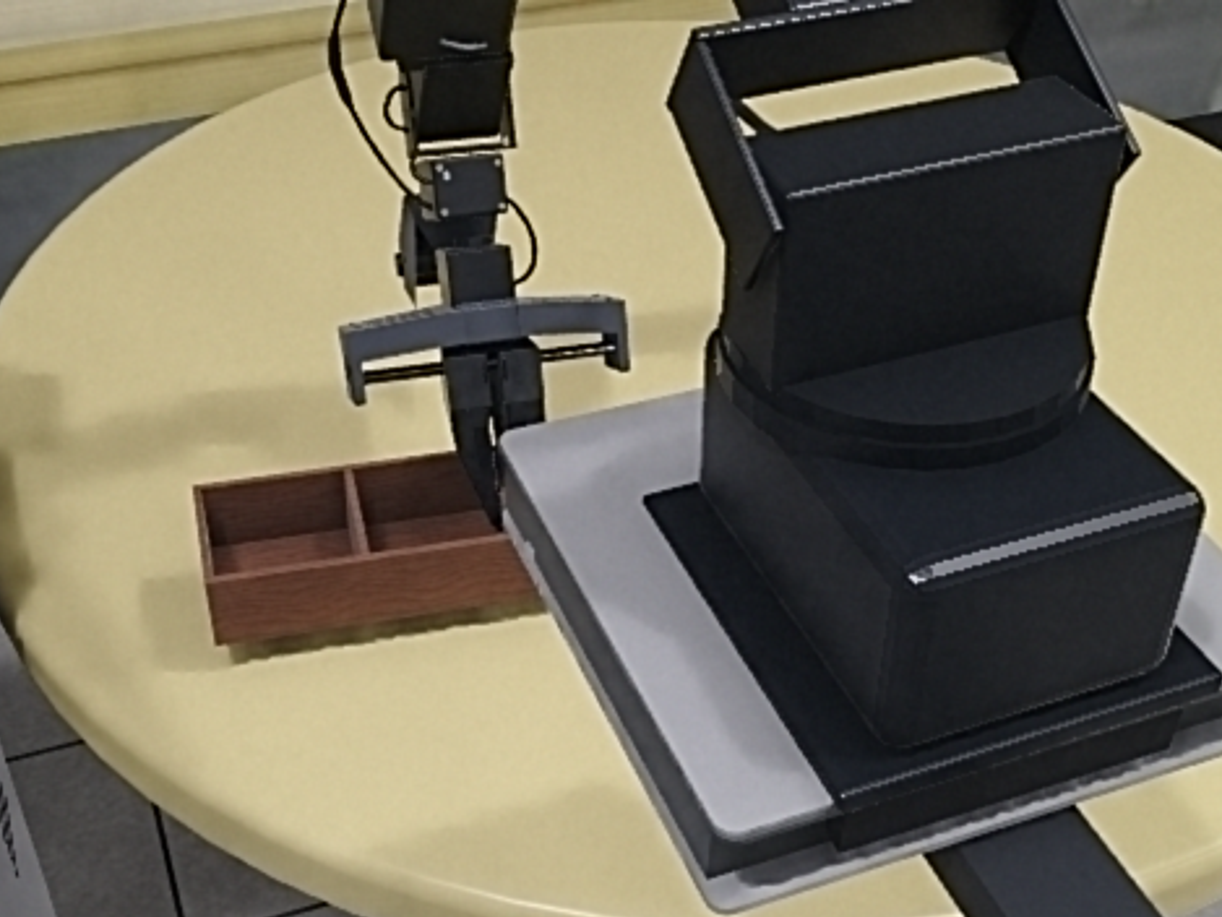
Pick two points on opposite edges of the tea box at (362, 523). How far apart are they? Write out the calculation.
Actual size: about 8.5 cm
Endpoints: (353, 464), (377, 622)
Size in pixels = sqrt((377 - 353)^2 + (622 - 464)^2) = 160 px
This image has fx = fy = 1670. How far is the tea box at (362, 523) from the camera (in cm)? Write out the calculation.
Distance from the camera = focal length * actual size / size in pixels = 1670 * 8.5 / 160 = 88.7 cm
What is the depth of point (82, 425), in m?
1.04
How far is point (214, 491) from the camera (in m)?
0.87
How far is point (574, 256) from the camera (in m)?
1.20
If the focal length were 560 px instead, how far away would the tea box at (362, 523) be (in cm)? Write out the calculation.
Distance from the camera = focal length * actual size / size in pixels = 560 * 8.5 / 160 = 29.8 cm
